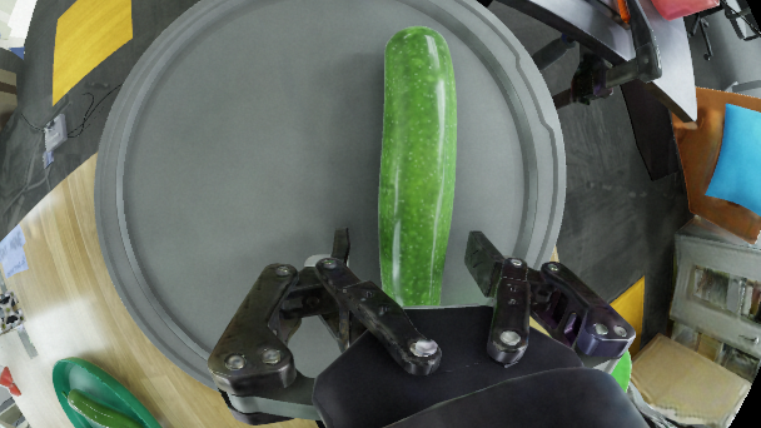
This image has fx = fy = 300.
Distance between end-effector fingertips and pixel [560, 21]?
approx. 227 mm
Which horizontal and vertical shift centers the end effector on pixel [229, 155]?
left: 112 mm, up: 46 mm
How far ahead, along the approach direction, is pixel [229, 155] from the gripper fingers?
approx. 26 mm
